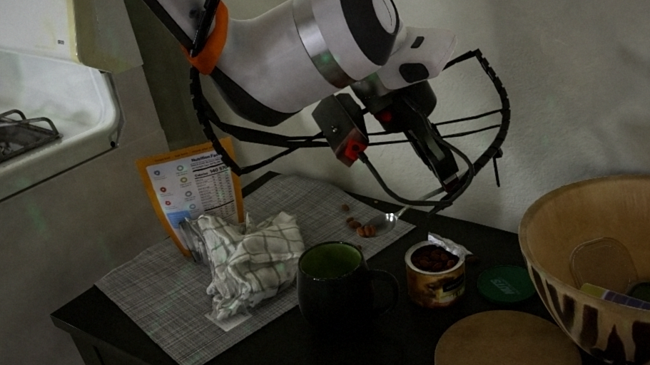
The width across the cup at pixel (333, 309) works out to 11 cm.
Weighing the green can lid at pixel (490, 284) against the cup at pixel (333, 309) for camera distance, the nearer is the cup.
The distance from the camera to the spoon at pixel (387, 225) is 82 cm.
